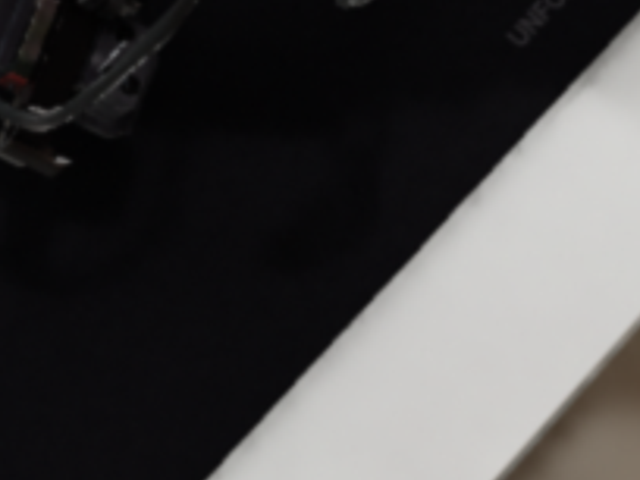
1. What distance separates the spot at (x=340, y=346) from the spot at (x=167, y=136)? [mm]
92
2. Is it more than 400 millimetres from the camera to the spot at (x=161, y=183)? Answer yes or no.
yes
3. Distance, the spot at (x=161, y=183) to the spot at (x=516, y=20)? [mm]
134
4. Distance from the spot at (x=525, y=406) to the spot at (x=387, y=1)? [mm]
148
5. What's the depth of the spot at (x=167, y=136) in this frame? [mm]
801
